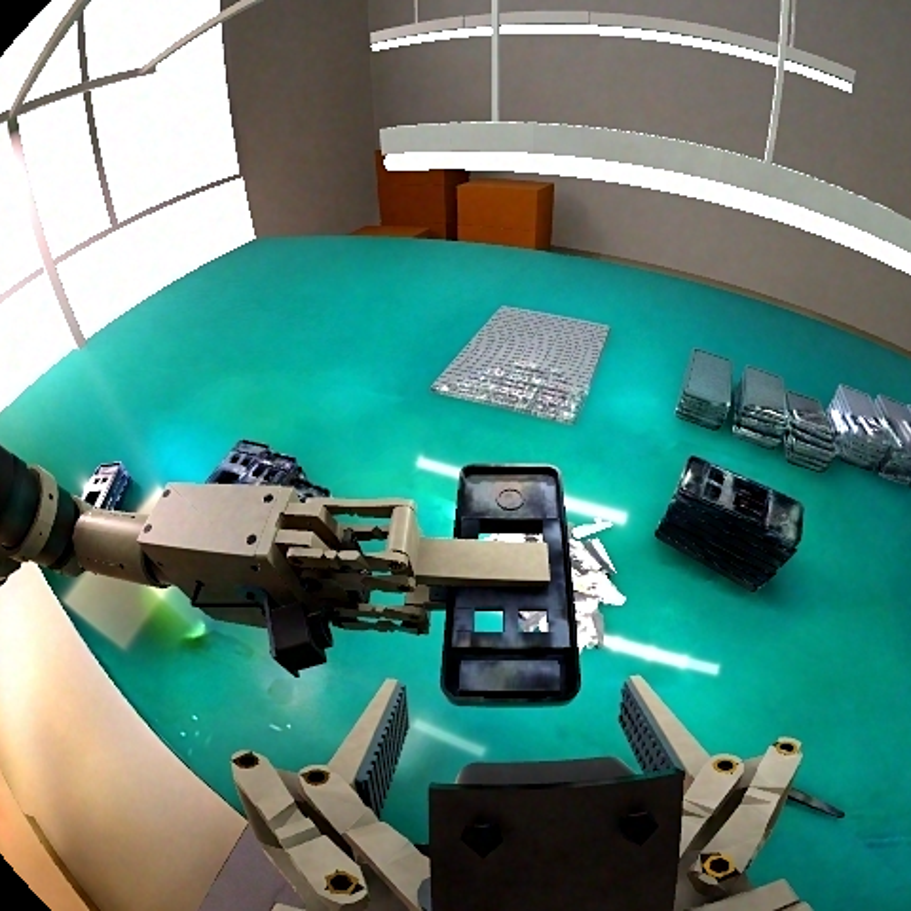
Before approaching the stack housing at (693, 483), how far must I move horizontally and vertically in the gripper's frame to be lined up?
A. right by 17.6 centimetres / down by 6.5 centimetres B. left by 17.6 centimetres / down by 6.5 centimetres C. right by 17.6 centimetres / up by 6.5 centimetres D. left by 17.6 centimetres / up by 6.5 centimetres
C. right by 17.6 centimetres / up by 6.5 centimetres

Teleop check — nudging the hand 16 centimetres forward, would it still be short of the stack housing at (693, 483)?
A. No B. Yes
B. Yes

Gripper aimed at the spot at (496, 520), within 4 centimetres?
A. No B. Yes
A. No

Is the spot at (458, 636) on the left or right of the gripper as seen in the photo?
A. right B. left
B. left

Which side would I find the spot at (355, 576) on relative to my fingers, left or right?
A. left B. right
A. left

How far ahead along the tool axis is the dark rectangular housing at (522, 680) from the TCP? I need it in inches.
0.4 inches

